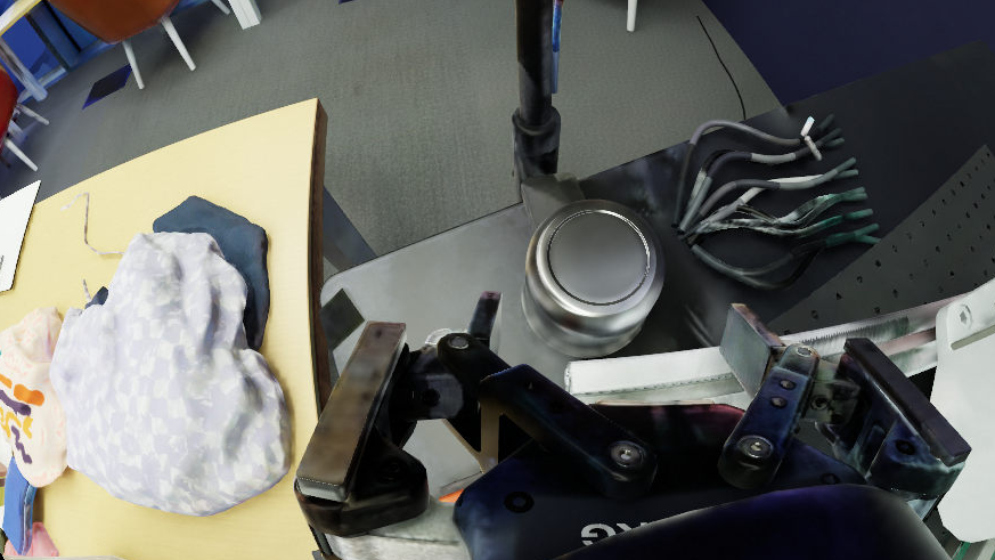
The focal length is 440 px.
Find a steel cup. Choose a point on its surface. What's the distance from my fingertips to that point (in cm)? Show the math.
Where the fingertips would meet: at (613, 308), depth ≈ 17.1 cm
Steel cup: at (594, 262), depth ≈ 20.0 cm
Forward = object depth - fingertip depth = 20.0 - 17.1 = 2.9 cm
Right of the fingertips ≈ -0.4 cm
Down from the fingertips ≈ -1.5 cm
Straight-line distance = √(forward² + right² + down²) = √(2.9² + (-0.4)² + (-1.5)²) = 3.3 cm
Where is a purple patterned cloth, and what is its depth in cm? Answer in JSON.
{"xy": [139, 382], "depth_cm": 20.8}
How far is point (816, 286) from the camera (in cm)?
25.5
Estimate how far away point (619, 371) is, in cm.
18.4
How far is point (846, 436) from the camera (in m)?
0.101
